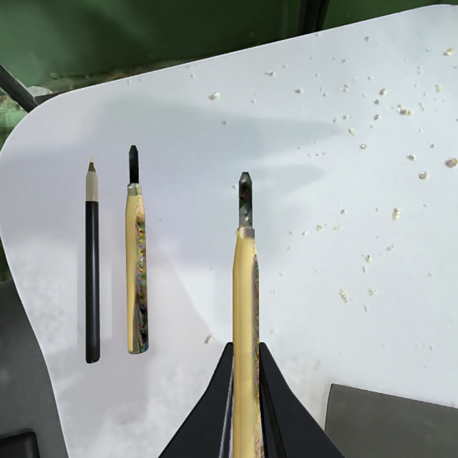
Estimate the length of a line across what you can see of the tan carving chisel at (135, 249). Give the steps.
True size ≈ 13.8 cm
Opposite edges: (133, 145), (138, 354)
Size in the image = √((138 - 133)² + (354 - 145)²) = 209 px
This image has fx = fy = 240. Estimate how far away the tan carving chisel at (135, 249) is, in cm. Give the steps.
Distance from the camera = focal length · true size / size in the image = 240 · 13.8 / 209 = 15.8 cm
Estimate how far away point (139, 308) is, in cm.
15.5
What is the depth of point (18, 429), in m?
0.214
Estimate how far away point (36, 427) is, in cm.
21.5
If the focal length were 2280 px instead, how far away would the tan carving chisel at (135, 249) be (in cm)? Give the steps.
Distance from the camera = focal length · true size / size in the image = 2280 · 13.8 / 209 = 150.5 cm
